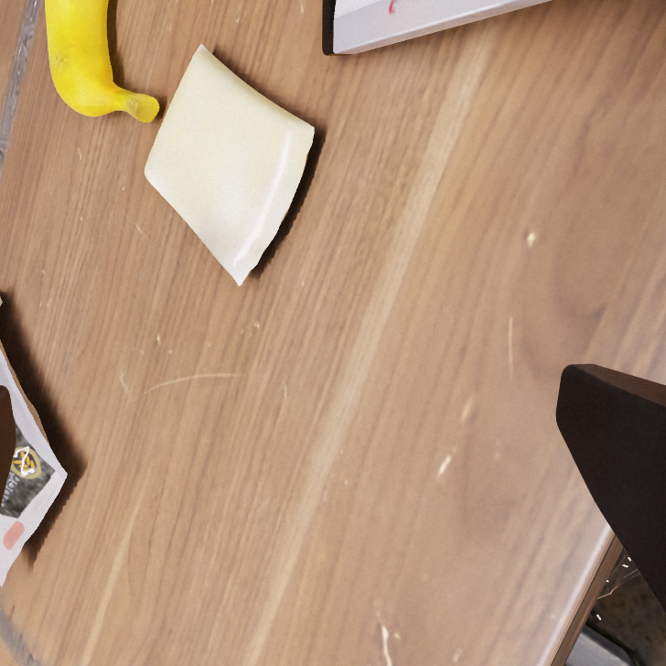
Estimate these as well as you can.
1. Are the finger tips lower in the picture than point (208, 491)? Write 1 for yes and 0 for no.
0
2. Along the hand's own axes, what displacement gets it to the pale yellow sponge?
4 millimetres left, then 11 millimetres up, then 246 millimetres forward
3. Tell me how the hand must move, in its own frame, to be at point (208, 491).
19 millimetres left, then 161 millimetres down, then 210 millimetres forward
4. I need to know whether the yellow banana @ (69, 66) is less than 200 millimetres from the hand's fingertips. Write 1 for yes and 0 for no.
0
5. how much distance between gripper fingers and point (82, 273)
about 358 millimetres
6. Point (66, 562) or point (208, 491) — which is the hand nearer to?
point (208, 491)
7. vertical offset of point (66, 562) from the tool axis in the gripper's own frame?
250 millimetres down
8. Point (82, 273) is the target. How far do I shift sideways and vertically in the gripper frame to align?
98 millimetres left, then 81 millimetres down
